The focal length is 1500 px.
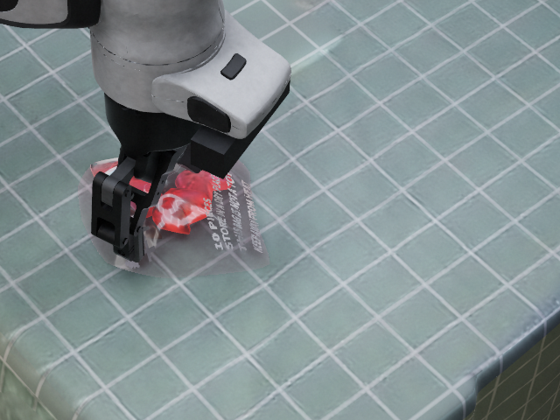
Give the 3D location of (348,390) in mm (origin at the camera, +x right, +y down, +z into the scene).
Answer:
(48, 127, 1060)

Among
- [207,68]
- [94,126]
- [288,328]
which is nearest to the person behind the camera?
[207,68]

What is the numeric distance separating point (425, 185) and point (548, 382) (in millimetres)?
191

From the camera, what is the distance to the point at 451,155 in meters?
1.20

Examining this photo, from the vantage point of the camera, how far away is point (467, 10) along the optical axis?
4.265 feet

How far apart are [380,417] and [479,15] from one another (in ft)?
1.35

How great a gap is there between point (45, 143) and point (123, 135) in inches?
7.17

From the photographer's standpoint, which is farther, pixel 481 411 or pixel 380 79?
pixel 380 79

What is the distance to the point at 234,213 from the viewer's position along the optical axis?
113.8cm

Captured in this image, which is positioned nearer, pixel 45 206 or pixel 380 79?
pixel 45 206

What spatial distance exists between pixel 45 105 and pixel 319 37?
9.44 inches

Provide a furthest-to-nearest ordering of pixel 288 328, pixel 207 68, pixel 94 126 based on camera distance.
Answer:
1. pixel 94 126
2. pixel 288 328
3. pixel 207 68

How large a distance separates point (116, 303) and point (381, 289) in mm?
195

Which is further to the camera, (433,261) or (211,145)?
(433,261)

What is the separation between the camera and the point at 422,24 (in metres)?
1.29

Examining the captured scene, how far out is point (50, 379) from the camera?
105.9 centimetres

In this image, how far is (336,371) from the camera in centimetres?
107.0

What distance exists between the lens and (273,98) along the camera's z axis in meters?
0.97

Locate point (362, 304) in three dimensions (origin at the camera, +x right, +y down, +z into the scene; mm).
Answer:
(61, 69, 1106)

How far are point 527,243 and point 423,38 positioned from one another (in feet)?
0.73

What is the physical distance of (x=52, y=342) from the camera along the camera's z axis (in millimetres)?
1073

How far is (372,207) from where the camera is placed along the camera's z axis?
116.2cm

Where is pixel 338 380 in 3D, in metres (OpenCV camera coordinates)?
(0.041, 0.121, 1.065)
